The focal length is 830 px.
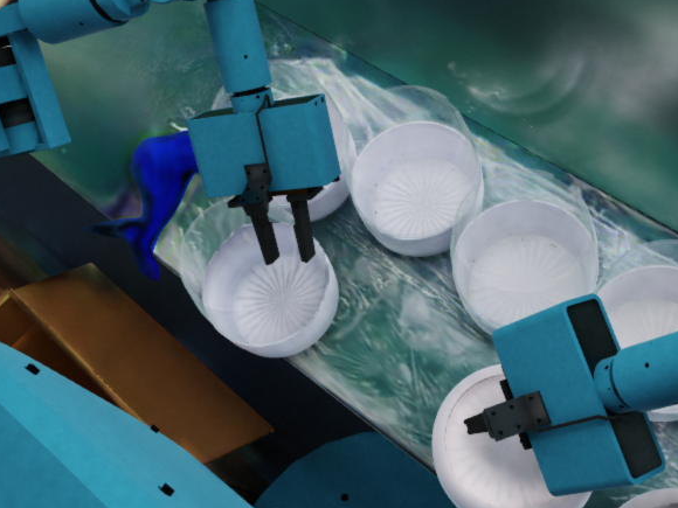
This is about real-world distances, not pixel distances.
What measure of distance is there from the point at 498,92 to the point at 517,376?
1.853 ft

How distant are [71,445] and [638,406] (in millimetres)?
404

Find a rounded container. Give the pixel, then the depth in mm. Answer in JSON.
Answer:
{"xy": [412, 132], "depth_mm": 1023}

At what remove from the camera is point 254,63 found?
796 millimetres

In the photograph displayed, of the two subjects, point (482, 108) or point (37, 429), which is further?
point (482, 108)

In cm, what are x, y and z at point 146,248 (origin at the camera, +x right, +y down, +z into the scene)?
(-26.6, -0.8, 114.6)

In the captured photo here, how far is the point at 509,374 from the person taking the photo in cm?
67.7

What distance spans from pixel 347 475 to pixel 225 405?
0.824 feet

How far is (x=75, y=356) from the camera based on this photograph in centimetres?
132.9

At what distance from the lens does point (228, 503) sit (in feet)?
1.578

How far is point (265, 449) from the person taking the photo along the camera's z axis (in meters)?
1.775

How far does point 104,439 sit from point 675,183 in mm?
840

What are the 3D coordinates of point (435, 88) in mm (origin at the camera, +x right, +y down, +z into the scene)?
(135, -232, 1156)

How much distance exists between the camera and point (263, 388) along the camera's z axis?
6.001 feet

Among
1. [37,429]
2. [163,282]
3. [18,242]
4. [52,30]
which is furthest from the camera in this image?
[18,242]

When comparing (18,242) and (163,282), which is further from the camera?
(18,242)

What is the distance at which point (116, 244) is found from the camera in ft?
6.782

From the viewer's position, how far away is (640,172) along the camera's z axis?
1.037m
